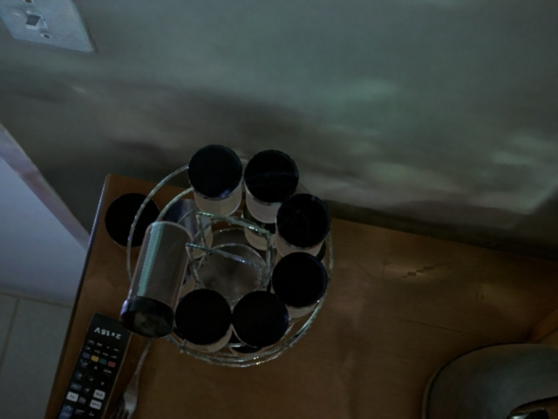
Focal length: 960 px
**What is the depth value of the black remote control at <83, 387>, in centimetres? Roughly is fine. Say it as you would aloud.**
Ninety-four centimetres.

**What is the depth value of the surface at <67, 145>, in centimetres? Roughly is fine. Say it as you would aloud.**
One hundred five centimetres.

**What is the depth value of the surface at <282, 3>, in centimetres? Roughly is fine. Say it as you would aloud.**
Sixty-one centimetres.

**What is the depth value of the surface at <472, 282>, in centimetres? Roughly is fine. Say it as you would aloud.**
One hundred centimetres.

**What is the depth value of the surface at <555, 388>, in centimetres? Roughly is fine. Say it as you would aloud.**
Seventy-nine centimetres.

**What is the depth value of the surface at <364, 15>, in centimetres? Roughly is fine. Say it as you would aloud.**
Sixty centimetres.

